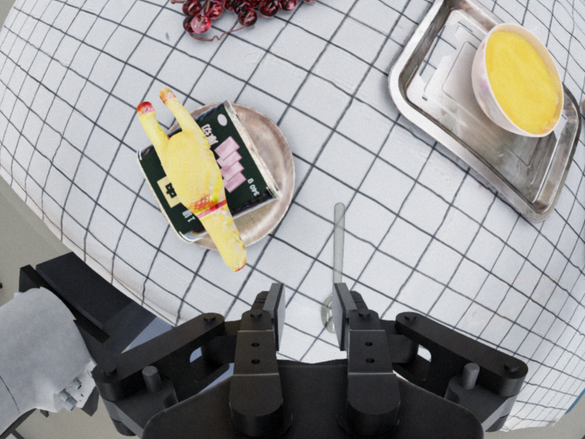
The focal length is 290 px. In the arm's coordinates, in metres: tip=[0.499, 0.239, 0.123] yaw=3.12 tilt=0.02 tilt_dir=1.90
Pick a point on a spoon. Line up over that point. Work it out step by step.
Spoon: pixel (339, 214)
Going straight down, the gripper lands at: (306, 246)
Gap right in the picture ~ 0.030 m
Gap up in the picture ~ 0.032 m
Picture right, in the arm's axes = (cos(yaw), sin(yaw)) = (cos(3.12), sin(3.12)) = (-1.000, 0.022)
Picture up, in the arm's axes = (-sin(yaw), cos(yaw)) = (-0.022, -1.000)
Move = gap right * picture right + gap up * picture up = 0.030 * (-1.000, 0.022) + 0.032 * (-0.022, -1.000) = (-0.031, -0.031) m
Goal = tip + move = (0.499, 0.239) + (-0.031, -0.031) = (0.468, 0.208) m
Length of the move = sqrt((-0.031)**2 + (-0.031)**2) = 0.044 m
Already lined up (within 0.02 m)? 0.044 >= 0.02, so no
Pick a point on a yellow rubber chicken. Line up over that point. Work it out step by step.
Yellow rubber chicken: pixel (199, 187)
Going straight down, the gripper lands at: (306, 246)
Gap right in the picture ~ -0.073 m
Gap up in the picture ~ 0.059 m
Picture right, in the arm's axes = (cos(yaw), sin(yaw)) = (cos(3.12), sin(3.12)) = (-1.000, 0.022)
Picture up, in the arm's axes = (-sin(yaw), cos(yaw)) = (-0.022, -1.000)
Move = gap right * picture right + gap up * picture up = -0.073 * (-1.000, 0.022) + 0.059 * (-0.022, -1.000) = (0.072, -0.061) m
Goal = tip + move = (0.499, 0.239) + (0.072, -0.061) = (0.571, 0.178) m
Length of the move = sqrt(0.072**2 + (-0.061)**2) = 0.094 m
Already lined up (within 0.02 m)? 0.094 >= 0.02, so no
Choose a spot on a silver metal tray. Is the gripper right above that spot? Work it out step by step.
Silver metal tray: pixel (453, 118)
Going straight down, the gripper lands at: (306, 246)
Gap right in the picture ~ 0.150 m
Gap up in the picture ~ 0.127 m
Picture right, in the arm's axes = (cos(yaw), sin(yaw)) = (cos(3.12), sin(3.12)) = (-1.000, 0.022)
Picture up, in the arm's axes = (-sin(yaw), cos(yaw)) = (-0.022, -1.000)
Move = gap right * picture right + gap up * picture up = 0.150 * (-1.000, 0.022) + 0.127 * (-0.022, -1.000) = (-0.153, -0.124) m
Goal = tip + move = (0.499, 0.239) + (-0.153, -0.124) = (0.346, 0.115) m
Length of the move = sqrt((-0.153)**2 + (-0.124)**2) = 0.197 m
Lined up (within 0.02 m)? 0.197 >= 0.02, so no
